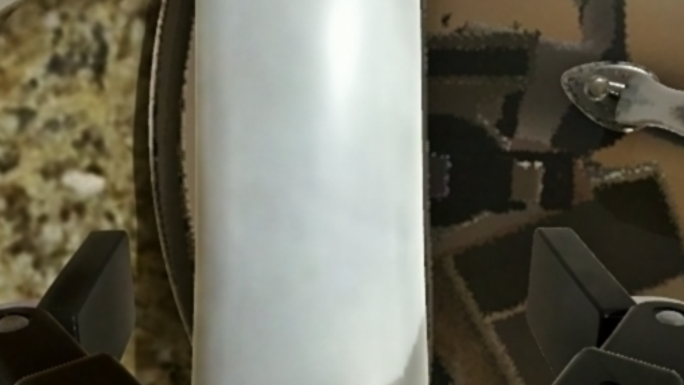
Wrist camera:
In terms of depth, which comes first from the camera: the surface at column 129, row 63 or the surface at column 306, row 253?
surface at column 306, row 253
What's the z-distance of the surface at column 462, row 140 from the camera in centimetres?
20.2
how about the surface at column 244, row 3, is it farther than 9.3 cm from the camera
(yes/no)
Yes.
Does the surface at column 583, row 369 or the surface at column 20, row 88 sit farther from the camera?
surface at column 20, row 88
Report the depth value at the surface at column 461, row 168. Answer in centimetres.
20.3
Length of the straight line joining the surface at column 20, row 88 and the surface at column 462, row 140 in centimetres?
12.1
